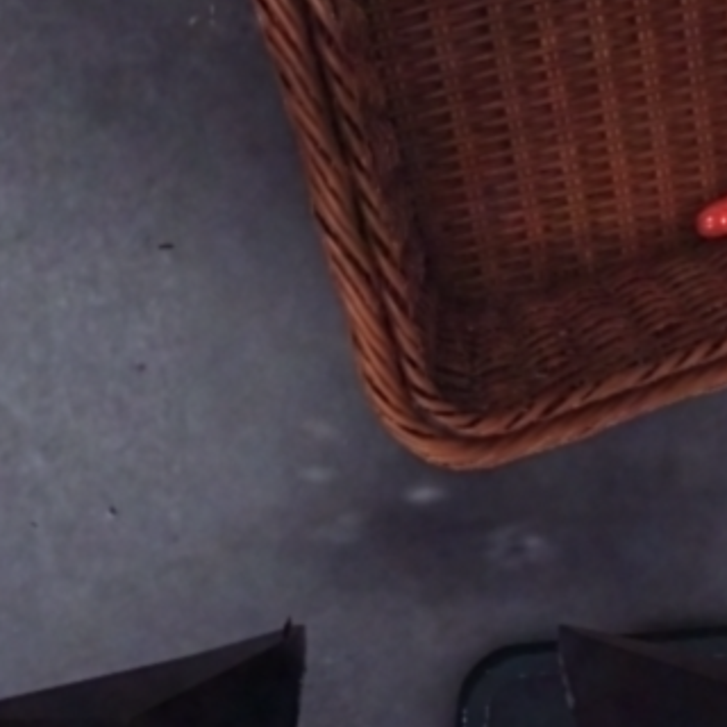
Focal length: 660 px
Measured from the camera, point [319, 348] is 0.239 metres away.
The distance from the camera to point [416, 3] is 0.213 metres.
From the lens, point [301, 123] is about 0.163 metres away.
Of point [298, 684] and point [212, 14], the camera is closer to point [298, 684].
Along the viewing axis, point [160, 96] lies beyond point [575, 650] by 0.088 metres.
